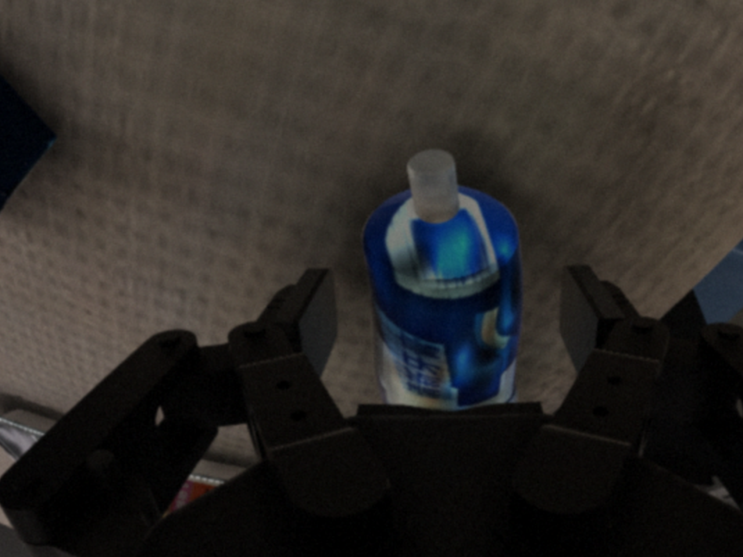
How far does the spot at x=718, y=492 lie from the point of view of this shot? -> I'd estimate 0.278 m.
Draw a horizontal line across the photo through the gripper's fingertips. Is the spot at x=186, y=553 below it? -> Yes.
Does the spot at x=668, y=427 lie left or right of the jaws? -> Right, I think.
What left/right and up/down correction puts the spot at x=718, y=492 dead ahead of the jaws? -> You'd go 0.171 m to the right and 0.181 m down.
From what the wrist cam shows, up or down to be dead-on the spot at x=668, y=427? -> Should be down.
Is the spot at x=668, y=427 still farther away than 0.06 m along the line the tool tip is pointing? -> yes
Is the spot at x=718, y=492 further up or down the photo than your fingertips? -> The spot at x=718, y=492 is further down in the photo.
